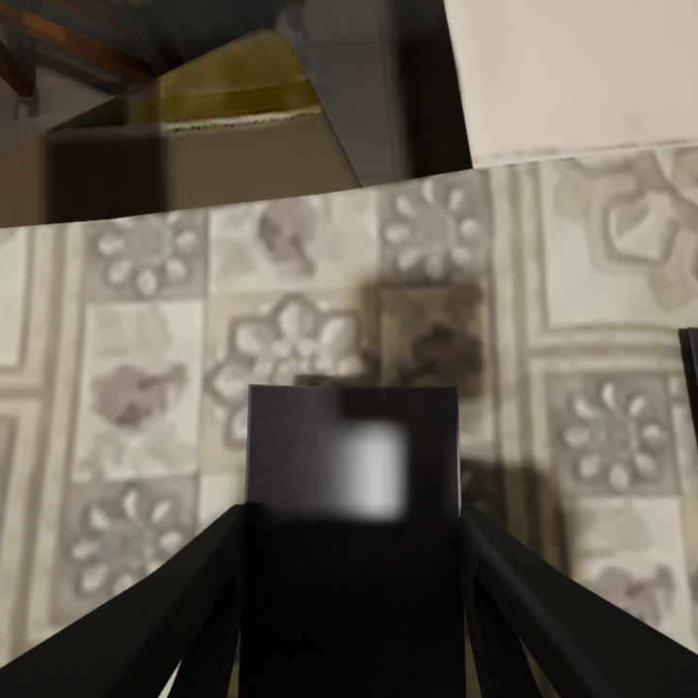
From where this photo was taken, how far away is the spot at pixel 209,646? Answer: 3.7 inches
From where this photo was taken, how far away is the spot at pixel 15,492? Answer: 6.0 inches
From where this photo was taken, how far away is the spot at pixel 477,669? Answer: 3.8 inches
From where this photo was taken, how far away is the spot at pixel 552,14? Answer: 7.7 inches
